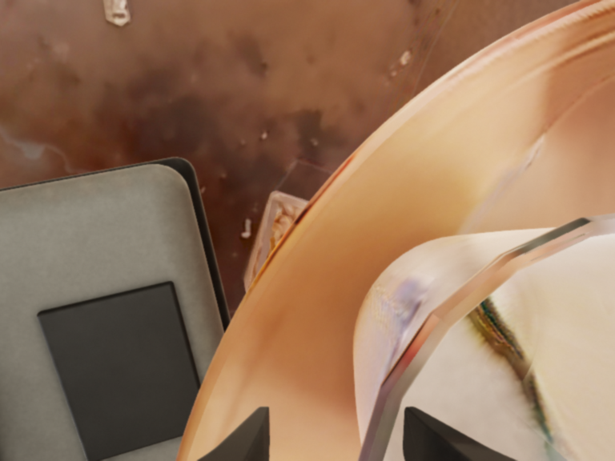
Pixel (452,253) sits 118 mm from the camera.
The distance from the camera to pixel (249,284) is 562 mm.
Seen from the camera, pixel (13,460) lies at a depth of 432 mm.
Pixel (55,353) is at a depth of 417 mm.
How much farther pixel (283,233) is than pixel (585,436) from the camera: 503 mm.
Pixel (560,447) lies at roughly 154 mm from the camera.
